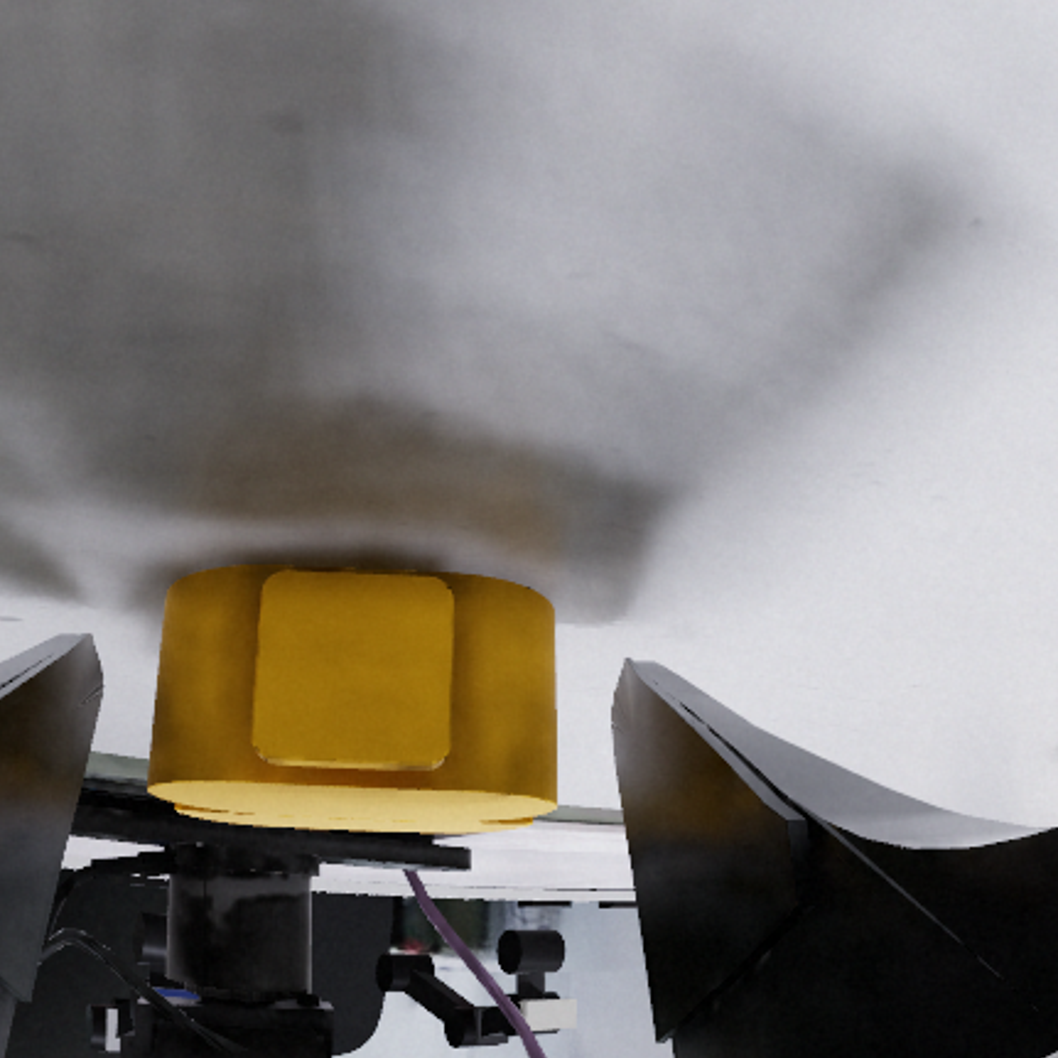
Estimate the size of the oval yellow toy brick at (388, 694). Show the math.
Actual size ~ 5.9 cm
Opposite edges: (157, 685), (557, 701)
Size in the image = sqrt((557 - 157)**2 + (701 - 685)**2) = 400 px
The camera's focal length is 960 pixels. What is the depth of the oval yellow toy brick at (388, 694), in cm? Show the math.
Depth = focal length * actual size / size in the image = 960 * 5.9 / 400 = 14.2 cm
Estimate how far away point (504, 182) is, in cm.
6.6
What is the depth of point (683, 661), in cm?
18.2
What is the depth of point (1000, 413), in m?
0.090
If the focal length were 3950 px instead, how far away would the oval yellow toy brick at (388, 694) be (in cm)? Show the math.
Depth = focal length * actual size / size in the image = 3950 * 5.9 / 400 = 58.3 cm
